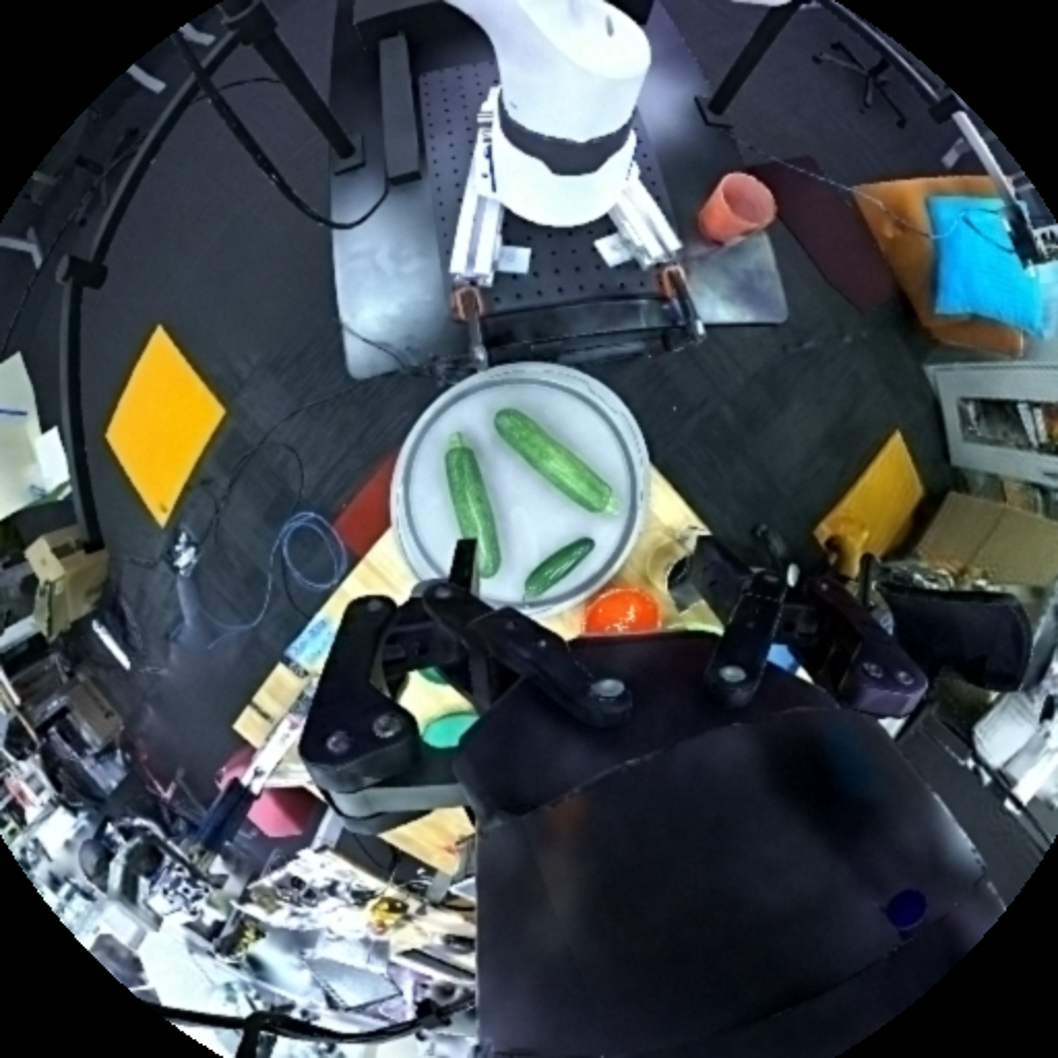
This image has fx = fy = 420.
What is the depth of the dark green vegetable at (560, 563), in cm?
54.1
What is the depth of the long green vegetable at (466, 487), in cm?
52.8
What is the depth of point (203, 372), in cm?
118.1
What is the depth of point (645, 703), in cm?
7.7
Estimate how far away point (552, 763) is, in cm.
6.4
